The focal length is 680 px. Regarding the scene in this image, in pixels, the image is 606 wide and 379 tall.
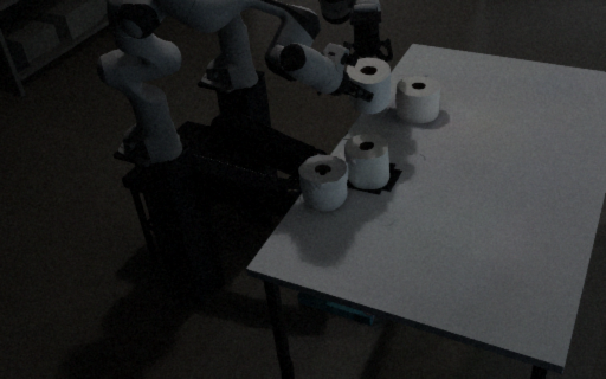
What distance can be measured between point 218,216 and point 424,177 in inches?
51.76

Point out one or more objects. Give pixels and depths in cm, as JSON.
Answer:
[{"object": "white toilet paper roll", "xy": [410, 104], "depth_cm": 215.7}]

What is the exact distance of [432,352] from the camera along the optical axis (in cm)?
240.0

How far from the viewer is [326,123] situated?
357.1cm

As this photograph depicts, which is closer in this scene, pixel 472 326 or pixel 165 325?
pixel 472 326

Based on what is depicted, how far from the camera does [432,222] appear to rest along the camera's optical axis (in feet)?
5.996

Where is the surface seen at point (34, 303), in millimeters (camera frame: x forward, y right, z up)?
(2731, -1070, -456)

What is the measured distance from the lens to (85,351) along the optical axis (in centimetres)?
252.5

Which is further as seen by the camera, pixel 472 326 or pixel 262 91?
pixel 262 91

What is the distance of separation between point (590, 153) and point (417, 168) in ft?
1.663

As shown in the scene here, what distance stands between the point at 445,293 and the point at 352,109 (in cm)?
213.7

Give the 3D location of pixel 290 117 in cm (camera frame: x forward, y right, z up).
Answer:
(364.1, -6.6, 38.1)

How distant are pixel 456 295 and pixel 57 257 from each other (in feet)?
6.329

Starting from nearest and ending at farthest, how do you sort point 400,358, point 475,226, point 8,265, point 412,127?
point 475,226 → point 412,127 → point 400,358 → point 8,265

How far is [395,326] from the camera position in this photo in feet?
8.208

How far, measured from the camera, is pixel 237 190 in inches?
92.59

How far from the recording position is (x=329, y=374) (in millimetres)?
2360

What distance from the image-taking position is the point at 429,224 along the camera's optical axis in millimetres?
1821
